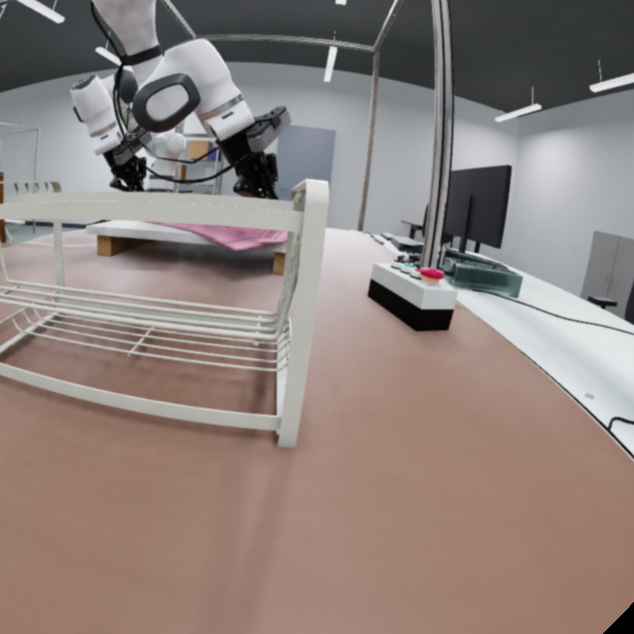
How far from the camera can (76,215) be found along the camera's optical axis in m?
0.160

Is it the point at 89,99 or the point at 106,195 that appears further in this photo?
the point at 89,99

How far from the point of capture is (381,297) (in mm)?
593

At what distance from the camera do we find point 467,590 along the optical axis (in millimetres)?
128

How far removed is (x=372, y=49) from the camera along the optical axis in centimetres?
158.1

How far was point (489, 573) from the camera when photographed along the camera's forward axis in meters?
0.138

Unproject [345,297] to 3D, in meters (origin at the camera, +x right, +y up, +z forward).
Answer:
(0.052, 0.036, 0.616)

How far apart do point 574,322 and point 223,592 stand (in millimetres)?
917

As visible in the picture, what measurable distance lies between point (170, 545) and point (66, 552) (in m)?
0.057

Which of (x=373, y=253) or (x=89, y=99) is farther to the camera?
(x=373, y=253)

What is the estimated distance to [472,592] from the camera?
0.127m

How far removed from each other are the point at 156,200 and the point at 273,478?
0.739ft

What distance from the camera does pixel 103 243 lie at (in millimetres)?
642

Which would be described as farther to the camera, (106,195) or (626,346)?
(626,346)

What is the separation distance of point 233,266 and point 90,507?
0.635m

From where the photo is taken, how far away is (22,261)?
1.705 ft

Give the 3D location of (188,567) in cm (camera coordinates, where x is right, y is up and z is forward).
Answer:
(-5.8, -12.9, 12.7)

